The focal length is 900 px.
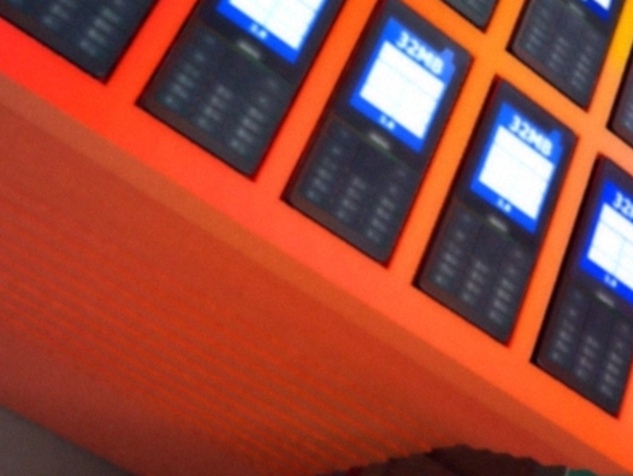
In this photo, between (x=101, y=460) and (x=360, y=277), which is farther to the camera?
(x=101, y=460)

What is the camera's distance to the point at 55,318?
702 millimetres

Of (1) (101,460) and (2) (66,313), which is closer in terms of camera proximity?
(2) (66,313)

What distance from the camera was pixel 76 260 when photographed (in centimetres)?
60.6

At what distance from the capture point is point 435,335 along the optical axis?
16.94 inches

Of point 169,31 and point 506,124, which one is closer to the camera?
point 169,31

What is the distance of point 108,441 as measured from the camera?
3.418ft

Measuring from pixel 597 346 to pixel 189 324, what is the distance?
0.28 meters

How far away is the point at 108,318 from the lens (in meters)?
0.67

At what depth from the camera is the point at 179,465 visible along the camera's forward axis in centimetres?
99.0

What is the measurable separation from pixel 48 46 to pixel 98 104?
0.101 feet

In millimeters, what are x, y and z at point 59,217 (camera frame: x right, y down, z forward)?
(-159, -13, 556)

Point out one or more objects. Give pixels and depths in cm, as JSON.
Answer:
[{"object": "black handsets", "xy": [579, 306], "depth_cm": 47.4}]

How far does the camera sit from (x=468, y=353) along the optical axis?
0.44m

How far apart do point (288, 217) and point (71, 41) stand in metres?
0.12

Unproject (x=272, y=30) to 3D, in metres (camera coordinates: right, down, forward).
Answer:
(-0.021, -0.097, 0.425)

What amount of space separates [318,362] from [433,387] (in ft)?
0.40

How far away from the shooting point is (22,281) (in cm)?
66.7
